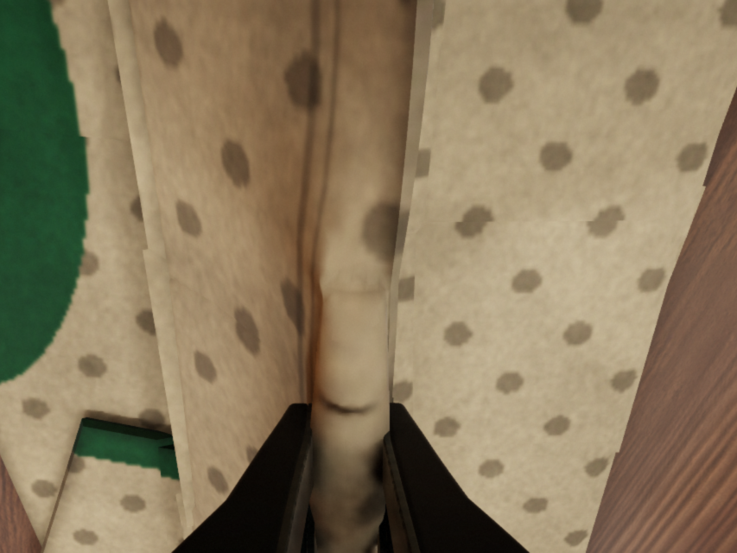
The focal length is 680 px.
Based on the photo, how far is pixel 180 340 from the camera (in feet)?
0.542

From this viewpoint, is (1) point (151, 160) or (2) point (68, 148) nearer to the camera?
(1) point (151, 160)

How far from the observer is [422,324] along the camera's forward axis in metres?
0.196

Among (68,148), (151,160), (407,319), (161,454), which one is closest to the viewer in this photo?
(151,160)

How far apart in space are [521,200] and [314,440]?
0.102 metres

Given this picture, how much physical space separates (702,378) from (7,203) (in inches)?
8.54

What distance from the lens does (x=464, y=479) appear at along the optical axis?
22.9 cm

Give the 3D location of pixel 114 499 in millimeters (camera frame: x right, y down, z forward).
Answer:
(-85, 75, 225)

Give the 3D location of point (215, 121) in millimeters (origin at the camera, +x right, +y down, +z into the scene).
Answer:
(-28, -28, 123)

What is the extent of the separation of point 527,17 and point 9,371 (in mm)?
176

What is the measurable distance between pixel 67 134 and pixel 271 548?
13.4cm

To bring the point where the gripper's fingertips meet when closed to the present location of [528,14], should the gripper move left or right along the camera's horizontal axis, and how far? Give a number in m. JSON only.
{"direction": "right", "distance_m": 0.040}

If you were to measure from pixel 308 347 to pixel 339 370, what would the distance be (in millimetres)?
18

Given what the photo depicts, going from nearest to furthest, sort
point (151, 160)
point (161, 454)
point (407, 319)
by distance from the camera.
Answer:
point (151, 160) → point (407, 319) → point (161, 454)

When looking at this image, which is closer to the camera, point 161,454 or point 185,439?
point 185,439

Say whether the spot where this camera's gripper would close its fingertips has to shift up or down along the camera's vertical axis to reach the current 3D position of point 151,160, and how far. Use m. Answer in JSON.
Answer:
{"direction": "up", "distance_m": 0.052}

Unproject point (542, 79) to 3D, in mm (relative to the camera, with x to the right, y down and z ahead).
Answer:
(41, -47, 163)

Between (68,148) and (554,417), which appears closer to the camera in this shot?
(68,148)

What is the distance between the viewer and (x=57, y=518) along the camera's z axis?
229mm

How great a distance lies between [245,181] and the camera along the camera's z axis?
12.2 centimetres

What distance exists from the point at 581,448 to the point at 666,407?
0.111ft

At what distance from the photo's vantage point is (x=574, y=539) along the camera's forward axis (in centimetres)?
24.8

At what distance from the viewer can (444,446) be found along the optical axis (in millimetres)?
221

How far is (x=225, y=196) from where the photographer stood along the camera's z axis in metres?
0.130

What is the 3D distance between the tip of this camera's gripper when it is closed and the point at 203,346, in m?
0.056

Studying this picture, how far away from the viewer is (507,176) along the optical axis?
0.574 feet

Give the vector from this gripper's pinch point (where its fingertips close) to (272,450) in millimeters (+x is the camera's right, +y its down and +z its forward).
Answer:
(-10, -3, -24)
